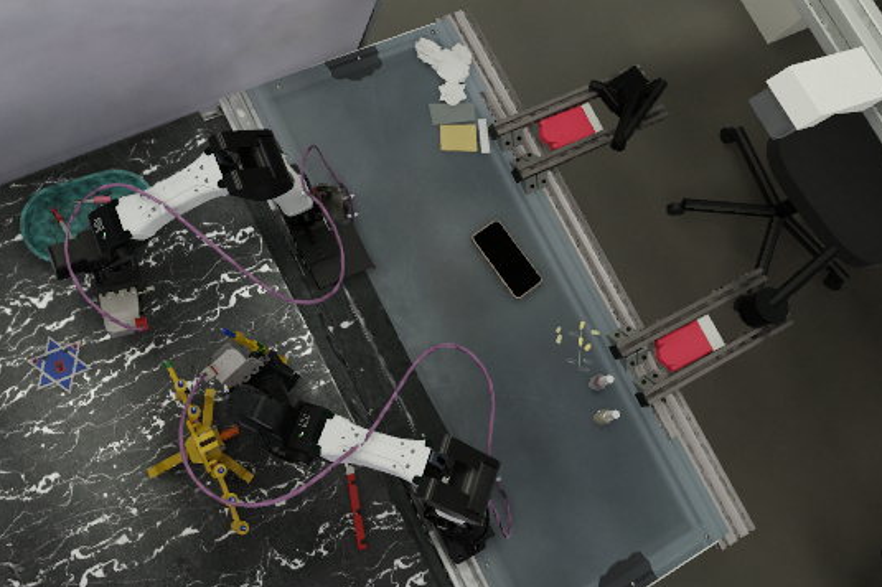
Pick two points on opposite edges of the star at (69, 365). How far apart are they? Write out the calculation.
Real size ≈ 10.9 cm
Endpoints: (28, 362), (92, 368)
Size in pixels = √((92 - 28)² + (368 - 362)²) = 64 px
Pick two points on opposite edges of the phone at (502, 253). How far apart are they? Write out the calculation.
Real size ≈ 16.0 cm
Endpoints: (483, 228), (530, 291)
Size in pixels = √((530 - 483)² + (291 - 228)²) = 79 px
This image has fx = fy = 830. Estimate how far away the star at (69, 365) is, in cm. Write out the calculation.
Depth = focal length × real size / size in pixels = 830 × 10.9 / 64 = 141.4 cm
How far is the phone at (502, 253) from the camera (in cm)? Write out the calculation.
Depth = focal length × real size / size in pixels = 830 × 16.0 / 79 = 168.1 cm
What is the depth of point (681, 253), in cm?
268.1
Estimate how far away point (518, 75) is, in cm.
274.5
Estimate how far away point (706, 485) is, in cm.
166.2
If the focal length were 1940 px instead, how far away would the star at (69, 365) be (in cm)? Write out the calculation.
Depth = focal length × real size / size in pixels = 1940 × 10.9 / 64 = 330.4 cm
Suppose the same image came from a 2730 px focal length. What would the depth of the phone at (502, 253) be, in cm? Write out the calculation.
Depth = focal length × real size / size in pixels = 2730 × 16.0 / 79 = 552.9 cm
